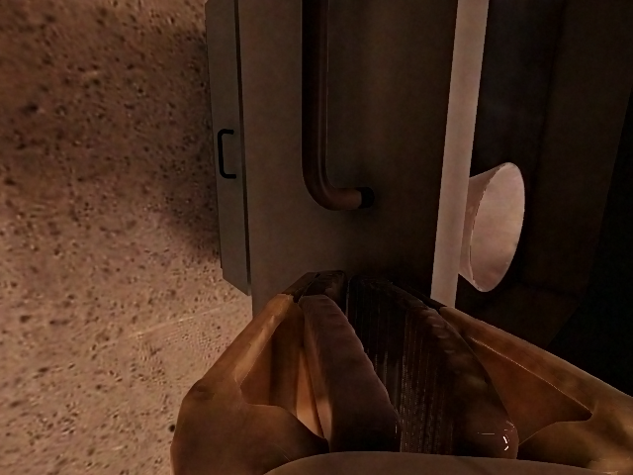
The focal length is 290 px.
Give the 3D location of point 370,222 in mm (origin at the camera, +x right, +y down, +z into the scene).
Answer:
(22, -6, 118)

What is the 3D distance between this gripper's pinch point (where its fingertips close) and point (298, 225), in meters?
0.048

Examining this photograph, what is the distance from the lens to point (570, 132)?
18.85 inches

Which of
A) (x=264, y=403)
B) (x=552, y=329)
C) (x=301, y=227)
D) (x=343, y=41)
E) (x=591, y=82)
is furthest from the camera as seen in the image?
(x=591, y=82)

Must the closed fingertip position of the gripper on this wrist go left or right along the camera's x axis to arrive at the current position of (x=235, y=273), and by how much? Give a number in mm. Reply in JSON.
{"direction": "left", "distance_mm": 195}

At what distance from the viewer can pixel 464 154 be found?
10.0 centimetres

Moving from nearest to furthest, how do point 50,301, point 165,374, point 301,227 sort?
point 301,227
point 50,301
point 165,374

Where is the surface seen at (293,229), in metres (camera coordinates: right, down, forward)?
(-0.013, -0.005, 0.163)

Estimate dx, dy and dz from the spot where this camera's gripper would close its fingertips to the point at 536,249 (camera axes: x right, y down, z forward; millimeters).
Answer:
(389, -2, 406)

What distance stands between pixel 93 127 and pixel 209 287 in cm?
46.2

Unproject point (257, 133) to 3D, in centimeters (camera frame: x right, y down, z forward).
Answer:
(-3.6, -6.4, 18.1)

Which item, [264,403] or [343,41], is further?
[343,41]

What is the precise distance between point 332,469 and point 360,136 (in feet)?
0.366

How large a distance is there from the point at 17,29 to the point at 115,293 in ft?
1.755

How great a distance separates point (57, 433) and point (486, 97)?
1.057 metres

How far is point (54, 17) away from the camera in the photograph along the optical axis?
552 mm

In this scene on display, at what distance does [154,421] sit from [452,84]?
102.4 cm

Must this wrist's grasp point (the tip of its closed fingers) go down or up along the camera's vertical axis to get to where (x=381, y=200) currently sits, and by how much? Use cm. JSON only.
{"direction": "up", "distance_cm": 3.8}

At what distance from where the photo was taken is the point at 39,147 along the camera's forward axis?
1.867ft

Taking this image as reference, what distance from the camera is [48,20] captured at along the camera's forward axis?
54.7cm

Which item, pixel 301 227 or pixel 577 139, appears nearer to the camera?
pixel 301 227

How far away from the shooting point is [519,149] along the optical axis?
458 mm

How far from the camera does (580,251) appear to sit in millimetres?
488

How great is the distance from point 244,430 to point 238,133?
1.925 ft

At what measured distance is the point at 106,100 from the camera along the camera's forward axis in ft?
2.034

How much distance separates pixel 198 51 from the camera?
71.2cm

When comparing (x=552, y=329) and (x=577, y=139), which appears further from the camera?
(x=577, y=139)
